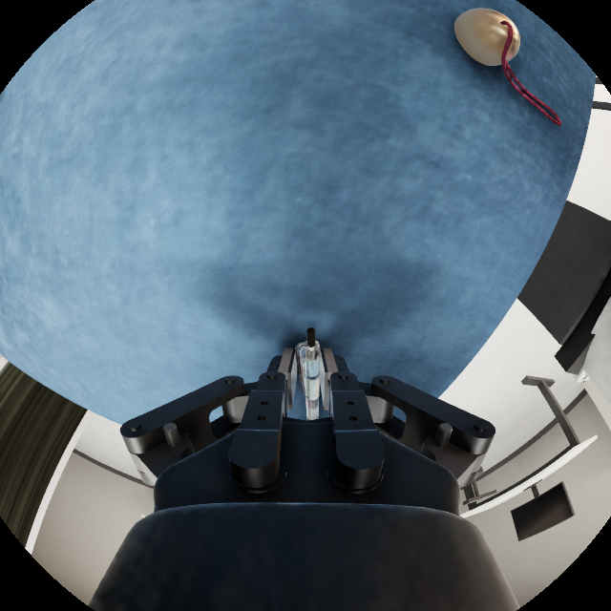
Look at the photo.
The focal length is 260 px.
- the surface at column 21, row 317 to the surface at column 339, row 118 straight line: 337 mm
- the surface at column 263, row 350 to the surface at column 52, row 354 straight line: 250 mm
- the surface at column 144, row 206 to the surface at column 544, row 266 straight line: 368 mm
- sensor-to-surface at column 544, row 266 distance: 199 mm
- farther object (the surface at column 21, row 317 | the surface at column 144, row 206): the surface at column 21, row 317
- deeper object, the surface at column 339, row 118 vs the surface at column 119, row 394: the surface at column 119, row 394
